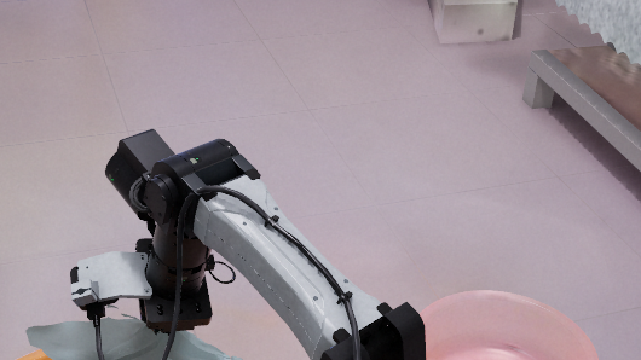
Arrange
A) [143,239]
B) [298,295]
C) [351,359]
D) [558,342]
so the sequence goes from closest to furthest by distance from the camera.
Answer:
1. [351,359]
2. [298,295]
3. [143,239]
4. [558,342]

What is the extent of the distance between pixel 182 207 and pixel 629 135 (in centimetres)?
120.4

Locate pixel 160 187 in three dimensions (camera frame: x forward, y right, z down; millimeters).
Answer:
(776, -137, 7)

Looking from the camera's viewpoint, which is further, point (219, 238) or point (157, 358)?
point (157, 358)

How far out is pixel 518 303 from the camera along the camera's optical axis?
1.376 m

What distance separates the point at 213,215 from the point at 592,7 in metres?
1.172

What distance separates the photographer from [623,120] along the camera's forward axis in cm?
180.1

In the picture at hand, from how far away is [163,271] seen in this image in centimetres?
87.5

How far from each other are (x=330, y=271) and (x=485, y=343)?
72.7cm

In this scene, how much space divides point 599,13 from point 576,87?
26.0 centimetres

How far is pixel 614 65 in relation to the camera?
2.028 metres

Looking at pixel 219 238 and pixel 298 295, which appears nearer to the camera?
pixel 298 295

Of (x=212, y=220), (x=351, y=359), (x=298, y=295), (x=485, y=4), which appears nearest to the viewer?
(x=351, y=359)

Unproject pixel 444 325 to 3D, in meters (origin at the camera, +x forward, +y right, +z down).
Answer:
(1.372, 0.188, 0.222)

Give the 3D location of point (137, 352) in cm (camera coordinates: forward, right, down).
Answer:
(98.4, -19.9, 18.7)

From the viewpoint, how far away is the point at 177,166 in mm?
781

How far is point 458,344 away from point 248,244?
72.6cm

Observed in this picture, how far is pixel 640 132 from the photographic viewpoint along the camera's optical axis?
1762 millimetres

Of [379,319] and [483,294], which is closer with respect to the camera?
[379,319]

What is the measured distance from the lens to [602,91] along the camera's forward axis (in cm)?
191.6

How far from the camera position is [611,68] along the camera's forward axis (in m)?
2.016

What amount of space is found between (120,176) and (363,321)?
11.97 inches

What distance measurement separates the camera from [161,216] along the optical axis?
79.2 centimetres
